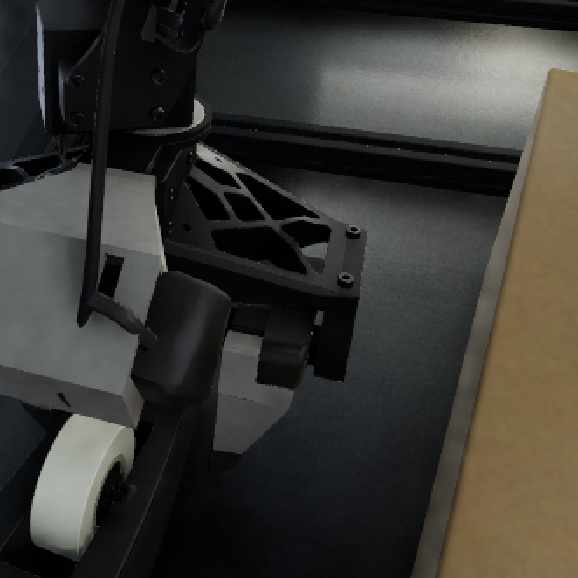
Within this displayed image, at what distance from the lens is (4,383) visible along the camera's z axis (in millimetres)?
201

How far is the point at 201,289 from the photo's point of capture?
0.204 metres

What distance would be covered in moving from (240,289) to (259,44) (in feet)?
1.153

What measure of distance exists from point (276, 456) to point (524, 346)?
148mm

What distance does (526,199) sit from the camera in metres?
0.315

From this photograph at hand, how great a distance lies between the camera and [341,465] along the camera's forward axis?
391 millimetres

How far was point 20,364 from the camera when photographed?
188mm

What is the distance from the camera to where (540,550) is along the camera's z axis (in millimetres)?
235

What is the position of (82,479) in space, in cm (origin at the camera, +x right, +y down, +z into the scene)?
(-7.0, 6.4, 30.2)

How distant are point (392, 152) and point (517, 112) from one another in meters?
0.106

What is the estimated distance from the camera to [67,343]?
0.621 feet

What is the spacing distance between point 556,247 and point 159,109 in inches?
5.45

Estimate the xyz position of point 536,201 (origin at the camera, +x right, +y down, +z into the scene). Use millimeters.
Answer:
(83, -31, 315)

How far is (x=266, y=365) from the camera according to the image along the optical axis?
0.290 meters

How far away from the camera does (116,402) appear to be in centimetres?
19.2

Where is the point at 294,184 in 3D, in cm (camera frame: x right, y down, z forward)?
(0.3, -6.0, 50.0)
